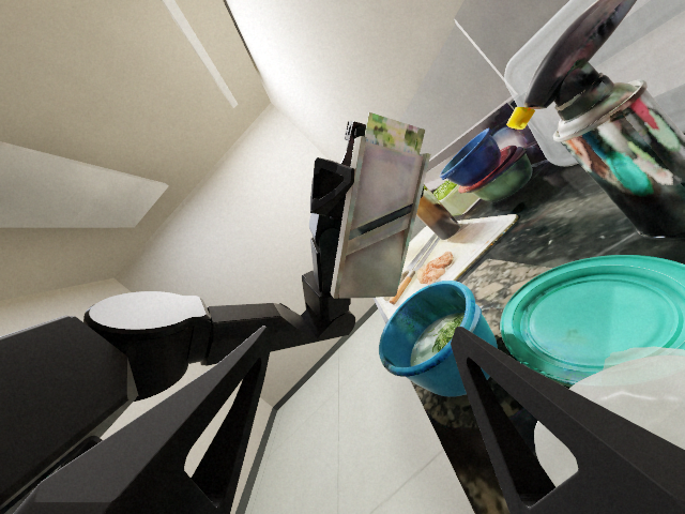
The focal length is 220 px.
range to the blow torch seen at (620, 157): 24.4cm
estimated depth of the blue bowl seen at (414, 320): 40.7cm
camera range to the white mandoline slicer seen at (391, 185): 23.4cm
